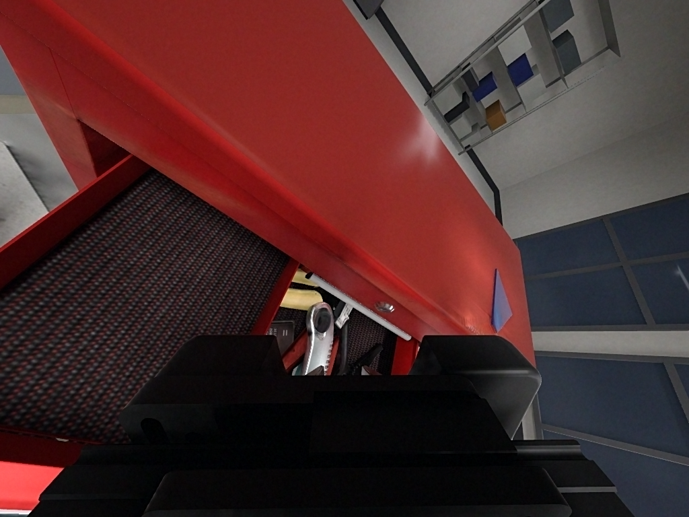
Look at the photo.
**Which of the flat blue-purple wedge and the spot at pixel (157, 185) is closer to the fingertips of the robot arm?
a. the flat blue-purple wedge
b. the spot at pixel (157, 185)**
b

**Tell me whether the spot at pixel (197, 44) is above or below the gripper axis in the wrist view, and how far.
a. 0.19 m down
b. 0.19 m up**
b

**From the camera, how far is the spot at pixel (197, 44)?
a. 0.12 m
b. 0.08 m
c. 0.20 m
d. 0.05 m**
a

**Fingertips: closer than 0.5 m to the spot at pixel (395, 363)?
a. No
b. Yes**
b

**Give the horizontal offset in the image from the fingertips to the spot at pixel (197, 44).
a. 0.08 m right
b. 0.08 m left**
b

